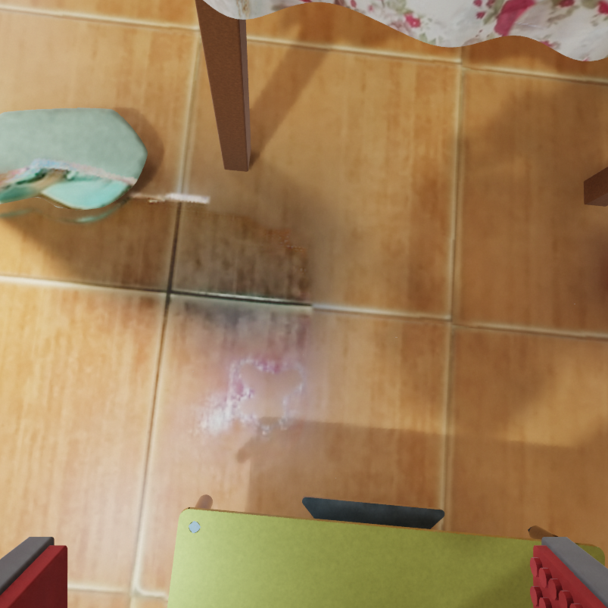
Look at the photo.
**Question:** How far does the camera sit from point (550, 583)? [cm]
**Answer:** 9.9 cm

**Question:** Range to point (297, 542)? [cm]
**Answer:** 68.1 cm

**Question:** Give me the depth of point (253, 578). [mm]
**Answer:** 672 mm

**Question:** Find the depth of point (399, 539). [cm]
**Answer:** 68.9 cm

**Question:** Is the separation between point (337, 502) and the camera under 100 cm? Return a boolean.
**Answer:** True

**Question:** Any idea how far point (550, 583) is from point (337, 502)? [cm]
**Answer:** 75.7 cm

